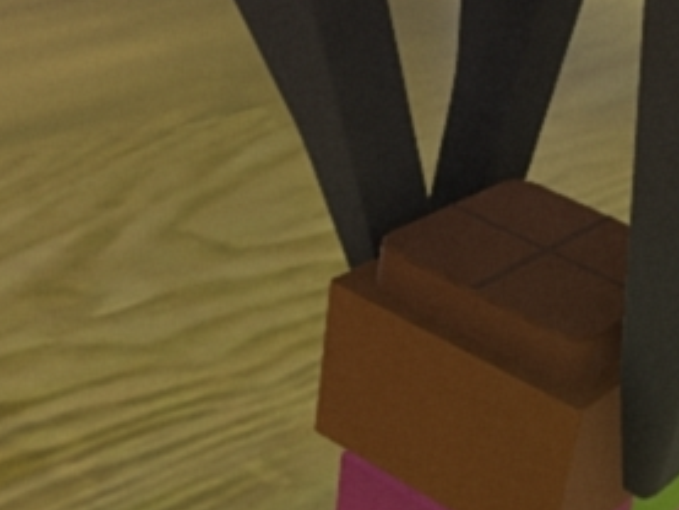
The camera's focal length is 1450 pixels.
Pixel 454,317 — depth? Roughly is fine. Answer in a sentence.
The distance between the lens and pixel 454,317 is 14 cm.
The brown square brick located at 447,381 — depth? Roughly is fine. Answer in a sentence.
The distance between the lens and the brown square brick located at 447,381 is 14 cm.
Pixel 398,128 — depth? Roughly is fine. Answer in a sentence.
The distance between the lens and pixel 398,128 is 15 cm.
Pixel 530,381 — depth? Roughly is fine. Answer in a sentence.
The distance between the lens and pixel 530,381 is 14 cm.
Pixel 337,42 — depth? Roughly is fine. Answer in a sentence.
The distance between the lens and pixel 337,42 is 14 cm.
